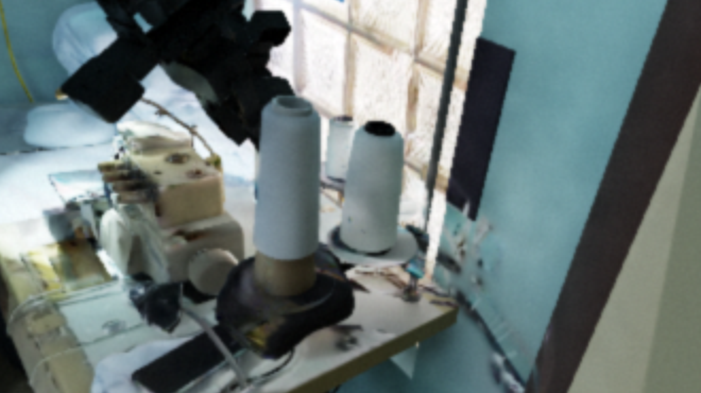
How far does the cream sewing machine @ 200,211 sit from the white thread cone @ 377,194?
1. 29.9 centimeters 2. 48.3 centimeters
1.
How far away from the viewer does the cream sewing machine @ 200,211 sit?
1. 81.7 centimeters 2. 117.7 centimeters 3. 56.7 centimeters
1.
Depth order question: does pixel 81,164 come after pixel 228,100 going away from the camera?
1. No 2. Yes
2.
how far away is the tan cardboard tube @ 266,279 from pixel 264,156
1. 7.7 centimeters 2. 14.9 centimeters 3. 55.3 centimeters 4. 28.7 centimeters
2.
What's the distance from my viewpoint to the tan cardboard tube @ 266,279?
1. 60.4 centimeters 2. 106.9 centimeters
1.
